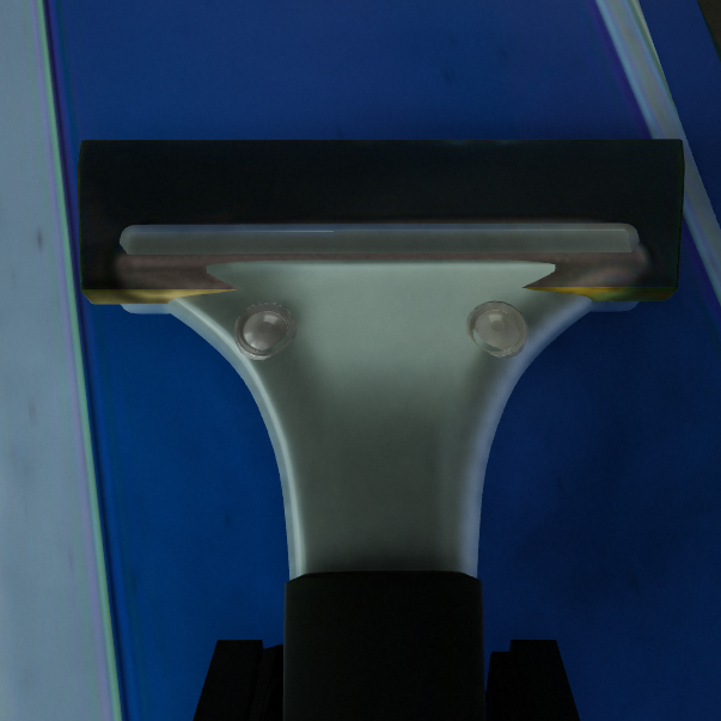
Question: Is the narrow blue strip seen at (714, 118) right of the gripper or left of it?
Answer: right

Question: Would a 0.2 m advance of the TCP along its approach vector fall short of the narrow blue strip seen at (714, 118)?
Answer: no

